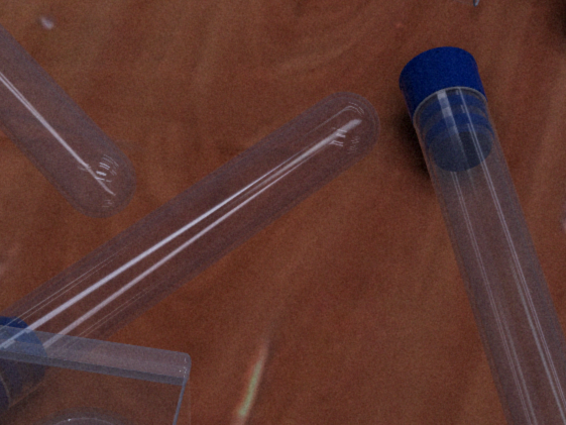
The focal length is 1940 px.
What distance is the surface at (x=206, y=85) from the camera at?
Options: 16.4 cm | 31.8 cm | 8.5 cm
31.8 cm
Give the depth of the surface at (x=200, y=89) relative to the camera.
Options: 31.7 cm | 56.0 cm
31.7 cm
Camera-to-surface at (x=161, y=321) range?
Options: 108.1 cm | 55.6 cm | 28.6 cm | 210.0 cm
28.6 cm
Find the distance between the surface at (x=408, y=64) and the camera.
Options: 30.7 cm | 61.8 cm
30.7 cm
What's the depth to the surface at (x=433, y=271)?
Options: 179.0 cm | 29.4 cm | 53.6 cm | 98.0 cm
29.4 cm
